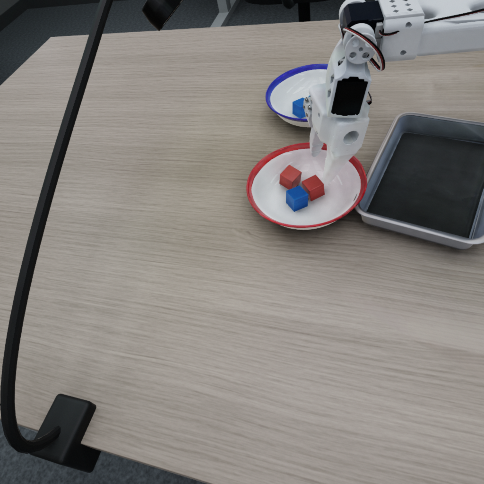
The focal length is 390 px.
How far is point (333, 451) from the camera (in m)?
0.32
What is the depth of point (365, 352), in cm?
36.7
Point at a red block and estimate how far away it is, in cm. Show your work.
Position in the image: (314, 185)
Endpoints: (309, 177), (318, 197)
Size in pixels = √((318 - 309)² + (197 - 177)²) = 22 px
True size ≈ 2.7 cm
Depth = focal length × true size / size in pixels = 390 × 2.7 / 22 = 47.9 cm
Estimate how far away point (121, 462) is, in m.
1.04
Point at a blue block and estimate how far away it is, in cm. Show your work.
Position in the image: (293, 197)
Endpoints: (292, 188), (301, 208)
Size in pixels = √((301 - 292)² + (208 - 188)²) = 22 px
True size ≈ 2.7 cm
Depth = focal length × true size / size in pixels = 390 × 2.7 / 22 = 47.9 cm
